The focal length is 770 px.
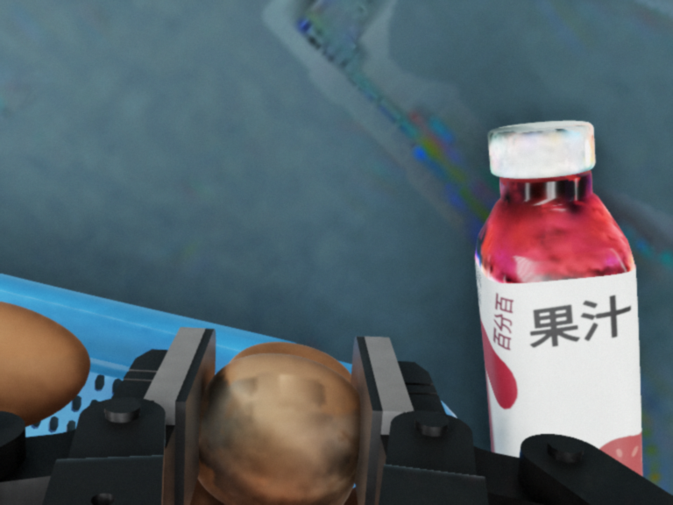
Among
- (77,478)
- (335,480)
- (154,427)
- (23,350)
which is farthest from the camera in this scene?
(23,350)

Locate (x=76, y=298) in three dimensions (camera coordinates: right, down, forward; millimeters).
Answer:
(-74, 13, 220)

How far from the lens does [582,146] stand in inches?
10.79

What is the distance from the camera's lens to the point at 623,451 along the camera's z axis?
0.949 feet

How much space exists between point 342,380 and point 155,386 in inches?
1.33

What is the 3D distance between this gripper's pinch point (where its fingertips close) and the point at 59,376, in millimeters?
51

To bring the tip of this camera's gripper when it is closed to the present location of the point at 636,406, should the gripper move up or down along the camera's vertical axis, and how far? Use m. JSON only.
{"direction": "down", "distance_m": 0.030}

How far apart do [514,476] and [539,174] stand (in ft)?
0.589

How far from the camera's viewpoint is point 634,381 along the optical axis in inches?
11.21

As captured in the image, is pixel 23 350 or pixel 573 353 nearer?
pixel 23 350

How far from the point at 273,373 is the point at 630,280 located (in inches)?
7.24

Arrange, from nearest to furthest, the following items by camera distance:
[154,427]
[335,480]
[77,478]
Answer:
[77,478] → [154,427] → [335,480]

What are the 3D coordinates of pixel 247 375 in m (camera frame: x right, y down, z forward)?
(-0.016, 0.022, 0.134)

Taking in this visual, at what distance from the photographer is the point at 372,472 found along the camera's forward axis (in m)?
0.122

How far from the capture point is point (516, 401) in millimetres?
288

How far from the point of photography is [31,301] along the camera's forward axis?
0.214 m

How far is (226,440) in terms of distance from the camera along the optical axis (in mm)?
132

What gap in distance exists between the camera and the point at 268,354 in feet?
0.459

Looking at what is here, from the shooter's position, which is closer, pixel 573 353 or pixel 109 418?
pixel 109 418

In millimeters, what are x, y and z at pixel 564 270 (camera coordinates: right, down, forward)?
(82, 6, 274)

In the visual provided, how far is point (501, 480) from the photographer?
0.359 feet

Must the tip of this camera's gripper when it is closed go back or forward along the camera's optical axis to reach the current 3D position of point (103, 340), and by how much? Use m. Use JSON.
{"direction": "forward", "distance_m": 0.068}

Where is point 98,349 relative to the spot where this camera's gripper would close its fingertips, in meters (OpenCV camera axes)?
(-0.057, 0.001, 0.068)

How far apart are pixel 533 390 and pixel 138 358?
0.596ft

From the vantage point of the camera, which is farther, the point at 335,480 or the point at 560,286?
the point at 560,286

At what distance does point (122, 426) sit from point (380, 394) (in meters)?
0.041
